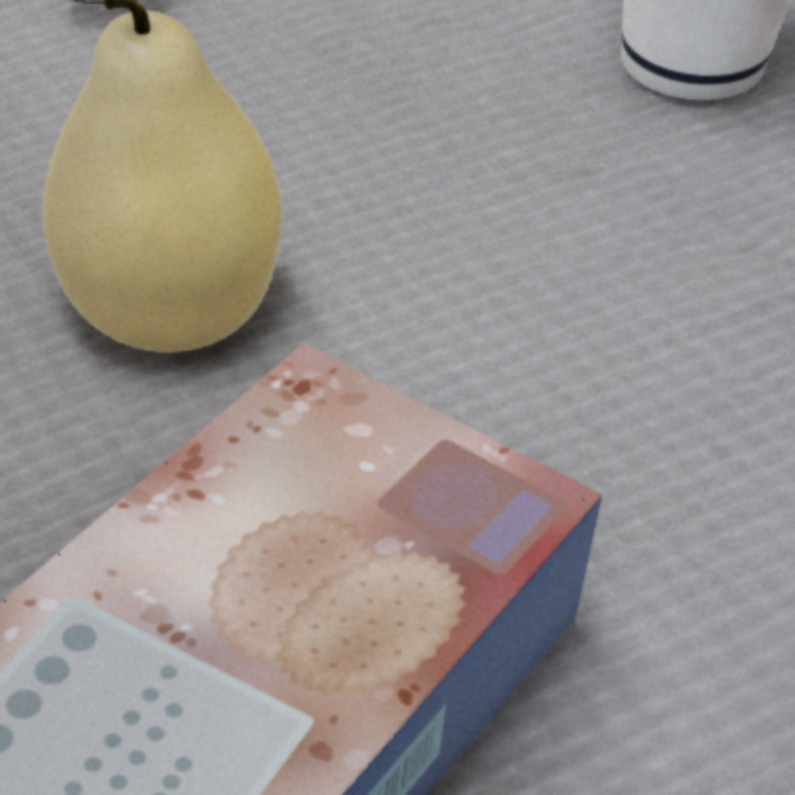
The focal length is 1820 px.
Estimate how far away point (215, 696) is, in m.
0.417
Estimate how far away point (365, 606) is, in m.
0.434
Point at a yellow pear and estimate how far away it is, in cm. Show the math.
Pixel: (174, 250)
Edges: (119, 342), (211, 70)
Span in pixels = sqrt((211 - 119)^2 + (342 - 70)^2) = 287 px
Real span ≈ 8.5 cm
Distance from the camera = focal length * real span / span in pixels = 1820 * 8.5 / 287 = 53.9 cm
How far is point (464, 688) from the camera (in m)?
0.437
